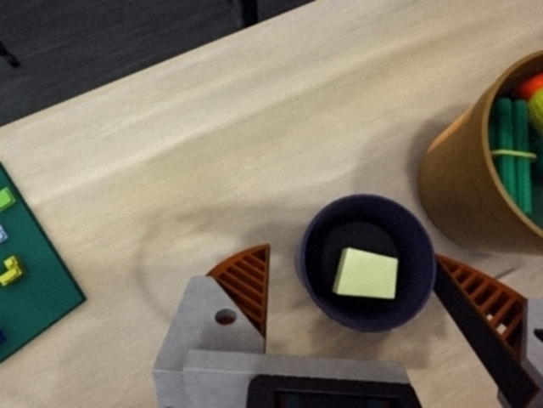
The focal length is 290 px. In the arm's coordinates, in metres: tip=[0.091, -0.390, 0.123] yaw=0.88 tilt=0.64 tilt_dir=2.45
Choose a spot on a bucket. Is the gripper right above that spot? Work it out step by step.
Bucket: pixel (466, 168)
Going straight down, the gripper lands at: (331, 268)
Gap right in the picture ≈ 0.071 m
Gap up in the picture ≈ 0.068 m
Picture right, in the arm's axes = (cos(yaw), sin(yaw)) = (cos(0.88), sin(0.88)) = (0.637, 0.771)
Picture up, in the arm's axes = (-sin(yaw), cos(yaw)) = (-0.771, 0.637)
Move = gap right × picture right + gap up × picture up = 0.071 × (0.637, 0.771) + 0.068 × (-0.771, 0.637) = (-0.007, 0.098) m
Target = tip + move = (0.091, -0.390) + (-0.007, 0.098) = (0.084, -0.292) m
Length of the move = √((-0.007)² + 0.098²) = 0.098 m
Lined up (within 0.02 m)? 0.098 ≥ 0.02, so no
